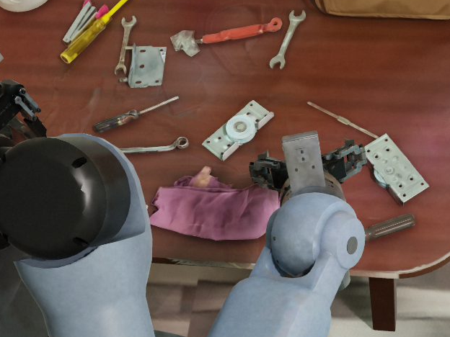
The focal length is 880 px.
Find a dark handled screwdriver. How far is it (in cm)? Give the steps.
Location: (104, 125)
Edge pixels: (95, 129), (177, 98)
Span in the image = √((177 − 95)² + (129 − 98)²) = 88 px
True span ≈ 13.9 cm
Distance from the camera = focal length × true span / span in the image = 880 × 13.9 / 88 = 139.0 cm
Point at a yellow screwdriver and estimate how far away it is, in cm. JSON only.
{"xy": [90, 37], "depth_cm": 147.2}
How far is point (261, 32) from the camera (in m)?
1.462
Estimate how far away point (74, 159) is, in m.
0.698
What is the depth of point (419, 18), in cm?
144.2
